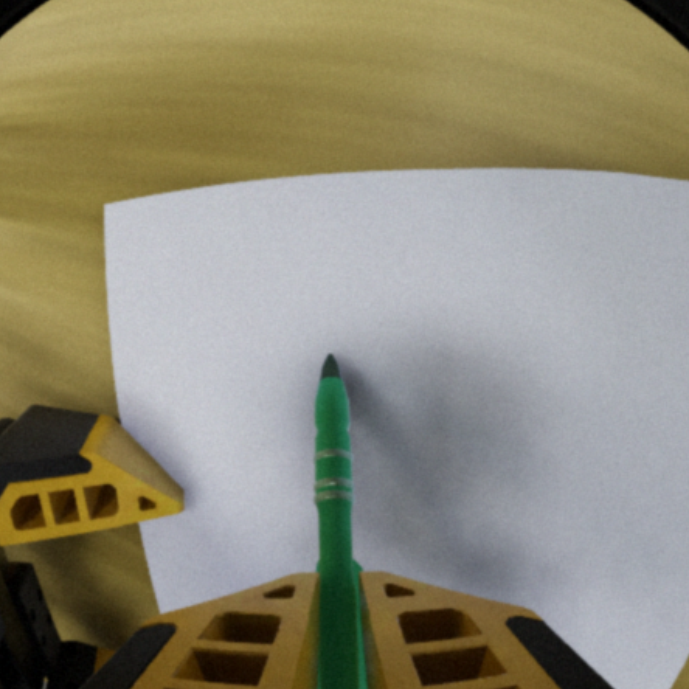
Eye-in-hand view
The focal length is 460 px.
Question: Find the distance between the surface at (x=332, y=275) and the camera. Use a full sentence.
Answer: From the viewpoint of this photo, the surface at (x=332, y=275) is 12.1 cm away.

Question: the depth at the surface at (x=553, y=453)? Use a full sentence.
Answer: The photo places the surface at (x=553, y=453) at a depth of 11.4 cm.

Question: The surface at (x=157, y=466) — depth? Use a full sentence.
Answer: The surface at (x=157, y=466) has a depth from the camera of 14.4 cm.

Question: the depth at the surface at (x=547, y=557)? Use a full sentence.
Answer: The distance from the camera to the surface at (x=547, y=557) is 11.9 cm.

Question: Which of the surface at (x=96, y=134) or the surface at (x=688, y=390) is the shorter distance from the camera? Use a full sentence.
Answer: Comparing how far the surface at (x=96, y=134) and the surface at (x=688, y=390) are from the camera, the nearer is the surface at (x=688, y=390).

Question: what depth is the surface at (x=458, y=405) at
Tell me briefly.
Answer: The scene depth at the surface at (x=458, y=405) is 11.9 cm.

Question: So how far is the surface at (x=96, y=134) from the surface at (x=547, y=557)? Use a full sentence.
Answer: The Euclidean distance from the surface at (x=96, y=134) to the surface at (x=547, y=557) measures 20.2 cm.

